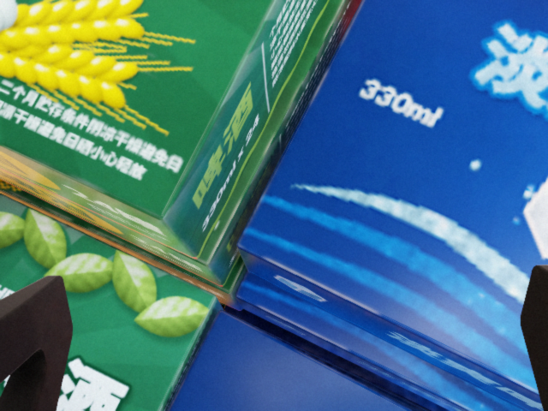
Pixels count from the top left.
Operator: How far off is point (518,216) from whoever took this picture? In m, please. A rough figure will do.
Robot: Roughly 0.42 m from the viewpoint.
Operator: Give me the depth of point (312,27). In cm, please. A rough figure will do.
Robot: 43 cm.
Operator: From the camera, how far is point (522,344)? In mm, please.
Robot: I'd estimate 400 mm.
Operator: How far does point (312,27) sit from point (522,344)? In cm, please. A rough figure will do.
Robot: They're about 25 cm apart.
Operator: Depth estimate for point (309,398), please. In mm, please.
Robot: It's 499 mm away.
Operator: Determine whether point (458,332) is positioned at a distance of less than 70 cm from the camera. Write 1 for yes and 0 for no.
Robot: 1
